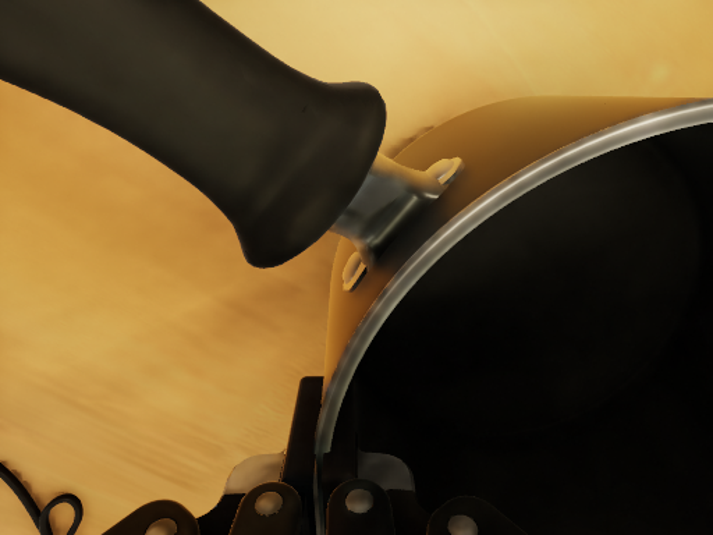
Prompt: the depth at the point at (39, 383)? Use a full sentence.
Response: The point at (39, 383) sits 24 centimetres from the camera.

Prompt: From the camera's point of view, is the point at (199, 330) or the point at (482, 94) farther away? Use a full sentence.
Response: Of the point at (482, 94) and the point at (199, 330), the one farther from the camera is the point at (199, 330).

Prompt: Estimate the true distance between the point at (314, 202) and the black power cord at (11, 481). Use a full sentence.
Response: The point at (314, 202) and the black power cord at (11, 481) sit about 29 centimetres from each other.

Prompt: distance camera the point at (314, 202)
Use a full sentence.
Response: The depth at the point at (314, 202) is 8 centimetres.

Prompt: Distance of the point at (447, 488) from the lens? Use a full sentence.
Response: Judging by eye, the point at (447, 488) is 19 centimetres from the camera.

